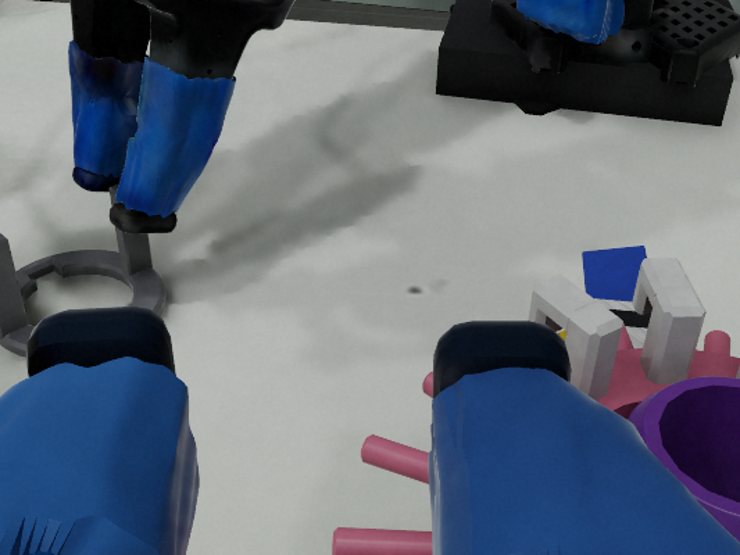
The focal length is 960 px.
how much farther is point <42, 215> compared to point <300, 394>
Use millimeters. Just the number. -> 70
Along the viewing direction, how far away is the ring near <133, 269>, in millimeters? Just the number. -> 298
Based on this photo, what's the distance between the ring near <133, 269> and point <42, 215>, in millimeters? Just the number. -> 57
